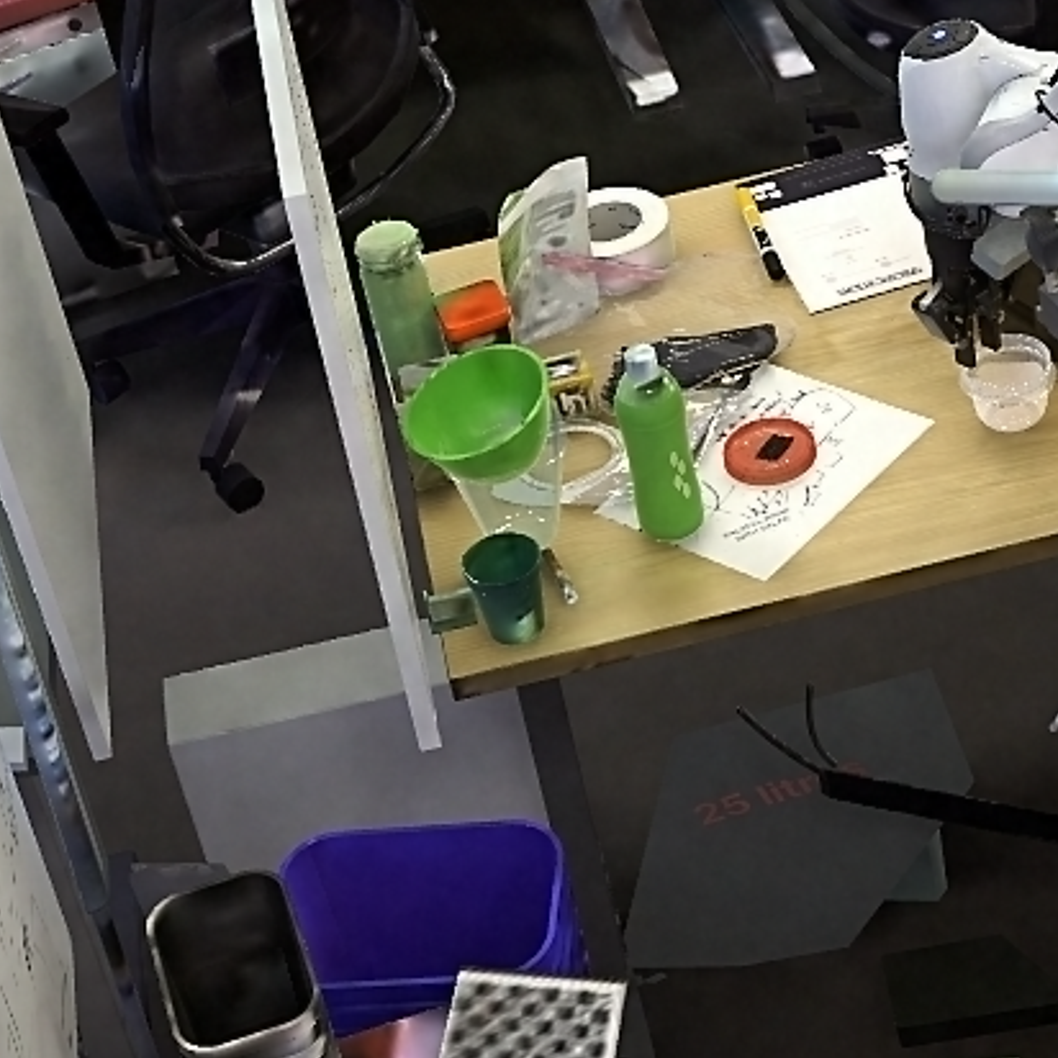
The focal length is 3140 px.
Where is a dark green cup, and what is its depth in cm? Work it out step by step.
Position in the image: (509, 620)
Opposite edges: (500, 534), (507, 643)
Size in the image = √((507 − 500)² + (643 − 534)²) = 109 px
True size ≈ 10.4 cm
Depth = focal length × true size ÷ size in the image = 3140 × 10.4 ÷ 109 = 299.6 cm
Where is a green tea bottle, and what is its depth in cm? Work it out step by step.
Position in the image: (658, 509)
Opposite edges: (629, 461), (690, 448)
Size in the image = √((690 − 629)² + (461 − 448)²) = 62 px
True size ≈ 6.0 cm
Depth = focal length × true size ÷ size in the image = 3140 × 6.0 ÷ 62 = 303.9 cm
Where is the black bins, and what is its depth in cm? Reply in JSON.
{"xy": [245, 959], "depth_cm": 274.7}
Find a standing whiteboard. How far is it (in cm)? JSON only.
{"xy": [340, 368], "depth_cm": 277.6}
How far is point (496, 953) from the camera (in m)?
3.13
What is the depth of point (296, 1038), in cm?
256.3
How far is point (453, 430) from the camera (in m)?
3.07
